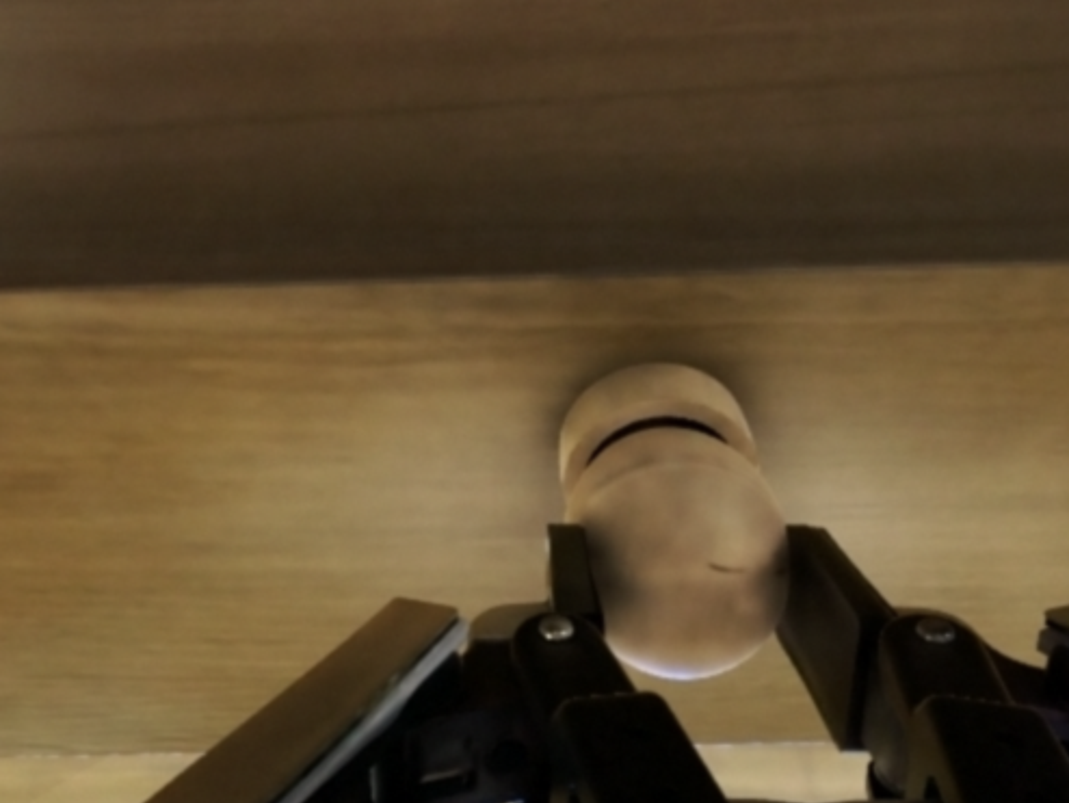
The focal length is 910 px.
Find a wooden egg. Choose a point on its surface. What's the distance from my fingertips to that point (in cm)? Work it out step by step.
Where the fingertips would meet: at (679, 572), depth: about 16.6 cm
Wooden egg: at (667, 557), depth: about 14.8 cm
Forward = object depth - fingertip depth = 14.8 - 16.6 = -1.8 cm
Right of the fingertips: about -0.5 cm
Down from the fingertips: about -0.5 cm
Total distance = sqrt(forward^2 + right^2 + down^2) = sqrt((-1.8)^2 + (-0.5)^2 + (-0.5)^2) = 1.9 cm
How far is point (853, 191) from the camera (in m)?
0.307
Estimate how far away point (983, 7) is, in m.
0.276
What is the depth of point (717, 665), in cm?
15.4
